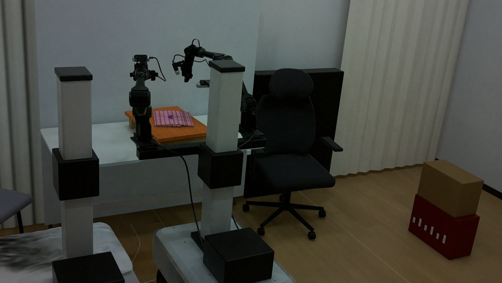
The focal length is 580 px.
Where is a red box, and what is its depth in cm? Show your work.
Position in the image: (424, 226)
Endpoints: (410, 219), (474, 241)
Apparent size = sqrt((474 - 410)**2 + (241 - 219)**2) = 68 px
Actual size ~ 46.0 cm
Distance = focal length * actual size / apparent size = 580 * 46.0 / 68 = 392.4 cm
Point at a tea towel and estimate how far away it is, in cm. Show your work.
Position in the image: (160, 117)
Endpoints: (153, 118), (191, 118)
Apparent size = 191 - 153 = 38 px
Actual size ~ 23.4 cm
Distance = focal length * actual size / apparent size = 580 * 23.4 / 38 = 357.2 cm
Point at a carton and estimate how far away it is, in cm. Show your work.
Position in the image: (456, 184)
Endpoints: (421, 173), (478, 203)
Apparent size = sqrt((478 - 421)**2 + (203 - 173)**2) = 64 px
Actual size ~ 42.3 cm
Distance = focal length * actual size / apparent size = 580 * 42.3 / 64 = 383.3 cm
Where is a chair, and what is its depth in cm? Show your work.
Position in the image: (294, 133)
Endpoints: (288, 211), (306, 72)
Apparent size = sqrt((306 - 288)**2 + (211 - 72)**2) = 140 px
Actual size ~ 98.9 cm
Distance = focal length * actual size / apparent size = 580 * 98.9 / 140 = 409.7 cm
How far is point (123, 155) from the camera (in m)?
3.258
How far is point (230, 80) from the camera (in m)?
2.711
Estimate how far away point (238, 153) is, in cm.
283.8
